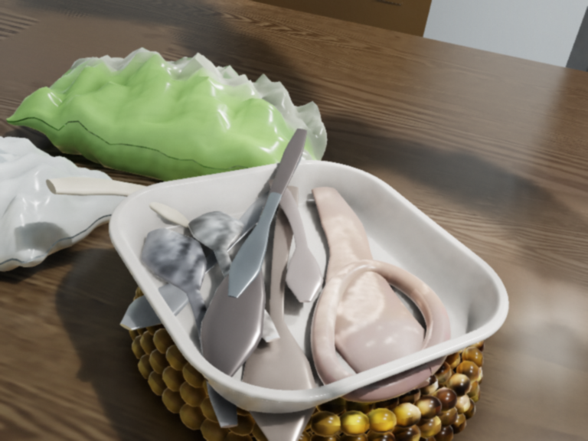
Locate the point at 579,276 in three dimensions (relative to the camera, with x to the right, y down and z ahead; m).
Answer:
(0.170, 0.034, 0.417)

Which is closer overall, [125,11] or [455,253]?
[455,253]

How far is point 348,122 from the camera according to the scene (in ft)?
1.831

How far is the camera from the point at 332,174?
37.9 centimetres

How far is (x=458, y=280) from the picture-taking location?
1.062 feet

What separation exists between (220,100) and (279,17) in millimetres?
371

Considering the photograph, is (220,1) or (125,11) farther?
(220,1)

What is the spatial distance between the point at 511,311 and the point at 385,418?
0.473 feet

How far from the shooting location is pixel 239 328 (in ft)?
0.880

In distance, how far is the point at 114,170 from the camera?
44.5 centimetres

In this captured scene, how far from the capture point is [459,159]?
529 mm

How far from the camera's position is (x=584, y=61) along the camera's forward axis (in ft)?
2.649

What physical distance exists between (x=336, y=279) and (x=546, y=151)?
1.060 feet

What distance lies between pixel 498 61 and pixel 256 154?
1.401 feet

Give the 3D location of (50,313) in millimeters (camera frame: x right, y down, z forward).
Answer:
(-114, 44, 328)

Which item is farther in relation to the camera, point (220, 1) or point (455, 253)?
point (220, 1)

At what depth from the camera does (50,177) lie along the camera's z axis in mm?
357
